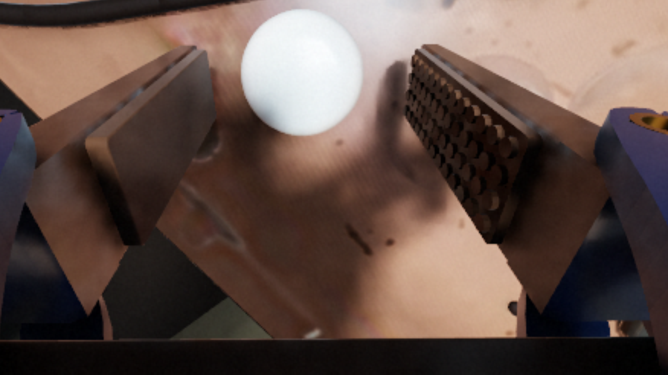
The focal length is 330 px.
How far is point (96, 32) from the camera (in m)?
0.109
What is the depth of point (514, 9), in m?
0.107
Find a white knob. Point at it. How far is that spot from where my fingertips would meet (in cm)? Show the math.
Where the fingertips would meet: at (309, 79), depth ≈ 9.9 cm
White knob: at (289, 63), depth ≈ 9.4 cm
Forward = object depth - fingertip depth = 9.4 - 9.9 = -0.5 cm
Right of the fingertips ≈ -0.6 cm
Down from the fingertips ≈ -0.4 cm
Distance = sqrt(forward^2 + right^2 + down^2) = sqrt((-0.5)^2 + (-0.6)^2 + (-0.4)^2) = 0.9 cm
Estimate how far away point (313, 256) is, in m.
0.133
